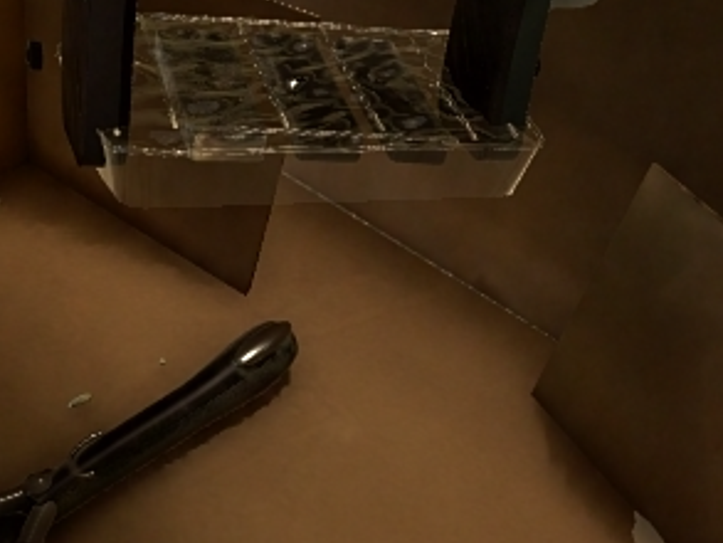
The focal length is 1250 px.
Prompt: Please report the distance between the lens and the spot at column 53, row 208. (in inches)
Response: 16.1 in

Prompt: What depth would a depth sensor at the camera report for the spot at column 376, row 388 (inches)?
Response: 14.5 in

Prompt: Distance, the spot at column 571, row 40 to the spot at column 494, row 539 (inches)?
Response: 6.4 in

Prompt: The spot at column 494, row 539 — depth (inches)?
Response: 13.1 in

